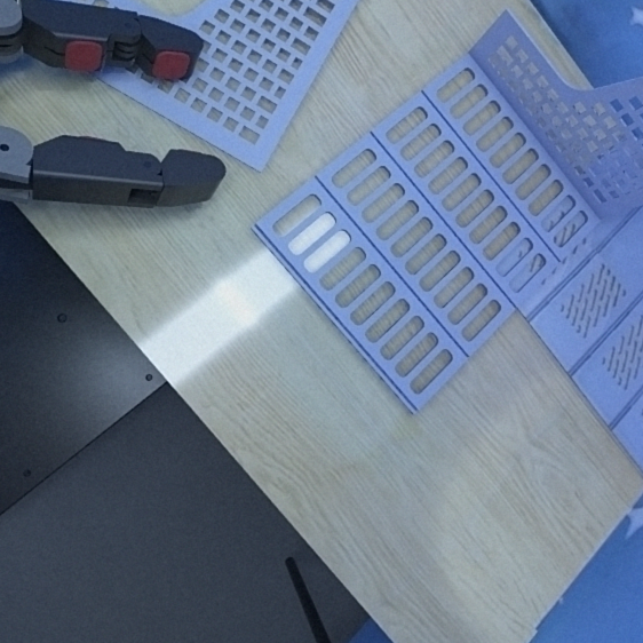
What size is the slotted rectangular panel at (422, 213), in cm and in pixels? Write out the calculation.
Actual span ≈ 25.1 cm
Opposite edges: (359, 140), (510, 314)
Span in pixels = √((510 − 359)² + (314 − 140)²) = 230 px
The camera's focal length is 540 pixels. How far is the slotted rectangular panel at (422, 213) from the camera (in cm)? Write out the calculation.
Depth = focal length × actual span ÷ span in pixels = 540 × 25.1 ÷ 230 = 58.9 cm
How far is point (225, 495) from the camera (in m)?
1.202
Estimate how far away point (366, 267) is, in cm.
55.9
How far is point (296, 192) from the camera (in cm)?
54.8
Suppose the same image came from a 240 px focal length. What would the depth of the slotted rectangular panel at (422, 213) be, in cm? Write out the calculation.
Depth = focal length × actual span ÷ span in pixels = 240 × 25.1 ÷ 230 = 26.2 cm
